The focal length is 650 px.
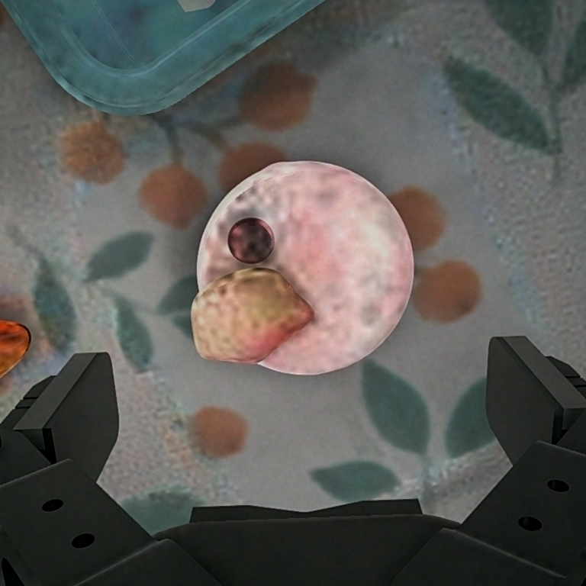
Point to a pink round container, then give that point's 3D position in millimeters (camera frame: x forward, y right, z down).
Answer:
(289,226), at (188, -1, -19)

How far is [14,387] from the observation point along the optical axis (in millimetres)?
232

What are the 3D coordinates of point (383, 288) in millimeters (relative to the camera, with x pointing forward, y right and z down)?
(194, 27, -1)

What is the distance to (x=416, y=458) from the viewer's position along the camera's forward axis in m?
0.245

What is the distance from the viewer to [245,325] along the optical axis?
185mm

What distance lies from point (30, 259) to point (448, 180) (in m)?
0.143

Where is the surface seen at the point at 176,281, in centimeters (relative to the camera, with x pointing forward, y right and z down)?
(22.3, -4.0, -0.4)

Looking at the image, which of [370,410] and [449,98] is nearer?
[449,98]

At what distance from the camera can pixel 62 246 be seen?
8.59 inches

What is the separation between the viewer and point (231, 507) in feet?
0.291

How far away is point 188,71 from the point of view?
0.516 ft

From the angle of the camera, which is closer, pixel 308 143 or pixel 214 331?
pixel 214 331

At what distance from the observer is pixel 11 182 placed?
212 millimetres

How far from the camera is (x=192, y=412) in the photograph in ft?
0.778

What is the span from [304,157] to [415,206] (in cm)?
4.1

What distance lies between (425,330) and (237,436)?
7.9cm

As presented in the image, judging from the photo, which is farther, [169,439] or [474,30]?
[169,439]

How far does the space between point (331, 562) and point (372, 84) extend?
16.4 centimetres
